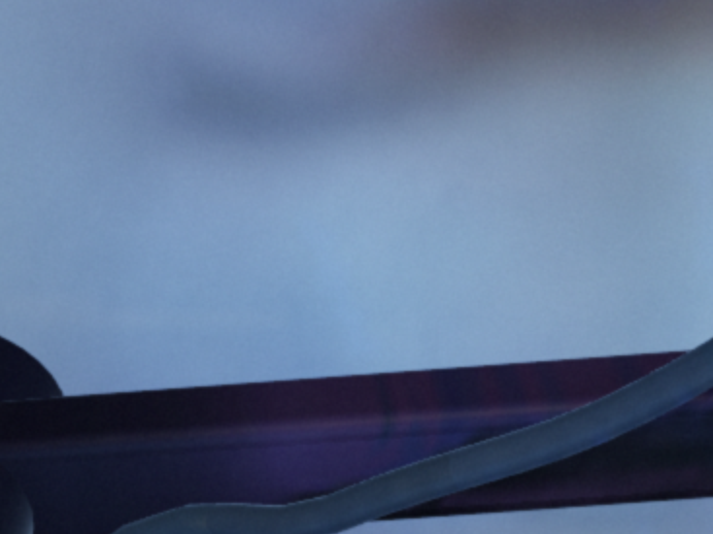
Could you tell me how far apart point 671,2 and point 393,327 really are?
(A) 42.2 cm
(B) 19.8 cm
B
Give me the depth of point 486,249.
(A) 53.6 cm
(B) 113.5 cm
A
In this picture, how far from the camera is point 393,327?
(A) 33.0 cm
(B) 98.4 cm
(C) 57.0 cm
C
